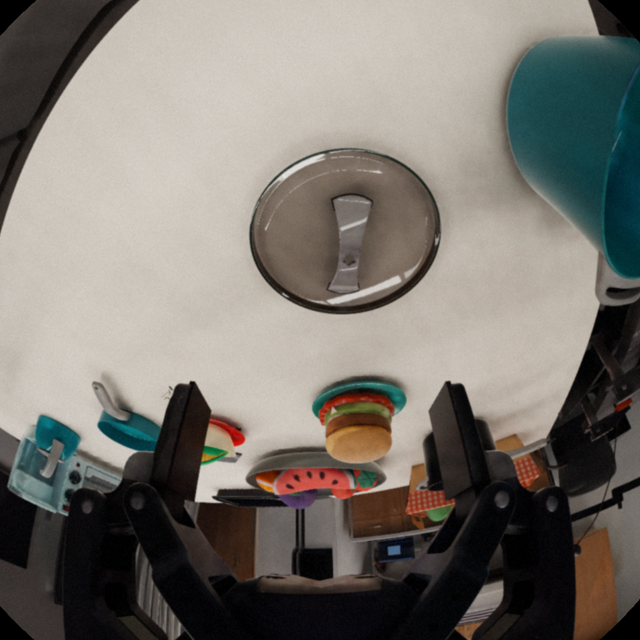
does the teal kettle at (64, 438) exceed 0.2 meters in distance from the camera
yes
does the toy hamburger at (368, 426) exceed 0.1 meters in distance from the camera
yes
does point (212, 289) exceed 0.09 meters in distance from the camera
yes
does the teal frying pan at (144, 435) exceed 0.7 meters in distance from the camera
no
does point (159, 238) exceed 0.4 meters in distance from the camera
no
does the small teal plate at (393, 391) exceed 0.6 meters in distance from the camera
no
